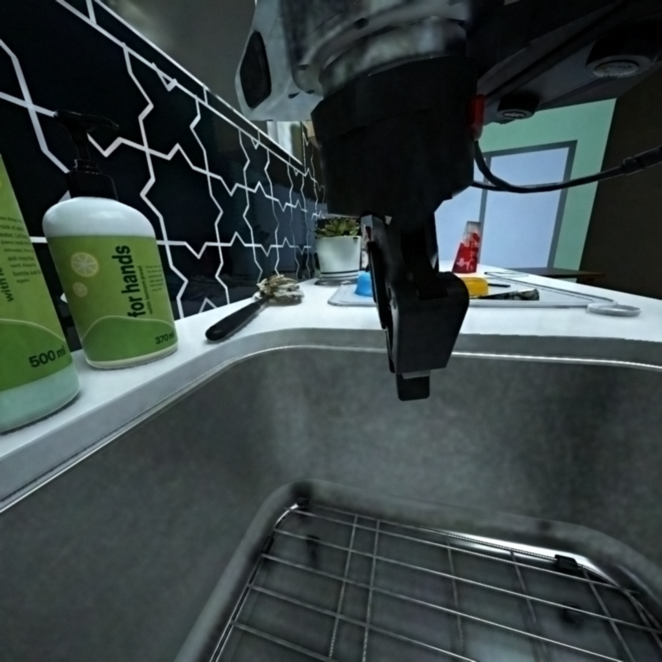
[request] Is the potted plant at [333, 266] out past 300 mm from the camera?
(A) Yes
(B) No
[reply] A
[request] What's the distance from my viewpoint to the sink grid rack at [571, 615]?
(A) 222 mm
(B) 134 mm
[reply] A
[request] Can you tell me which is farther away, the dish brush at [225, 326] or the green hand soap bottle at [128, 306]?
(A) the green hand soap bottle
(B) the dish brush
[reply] B
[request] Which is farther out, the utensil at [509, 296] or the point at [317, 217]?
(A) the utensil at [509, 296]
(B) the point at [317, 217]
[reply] B
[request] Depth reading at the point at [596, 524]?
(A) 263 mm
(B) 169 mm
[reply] A
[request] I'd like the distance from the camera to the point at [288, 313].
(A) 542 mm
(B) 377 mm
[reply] B
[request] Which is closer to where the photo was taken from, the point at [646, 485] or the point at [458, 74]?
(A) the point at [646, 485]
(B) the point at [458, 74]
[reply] B
